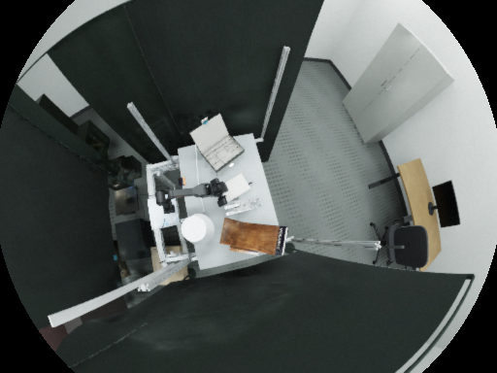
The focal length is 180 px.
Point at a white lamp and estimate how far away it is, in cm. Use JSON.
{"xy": [196, 228], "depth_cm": 87.9}
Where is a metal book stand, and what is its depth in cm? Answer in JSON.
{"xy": [246, 208], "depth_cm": 113.6}
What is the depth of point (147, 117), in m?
1.11
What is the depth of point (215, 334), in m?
0.46
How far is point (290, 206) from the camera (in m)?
2.13
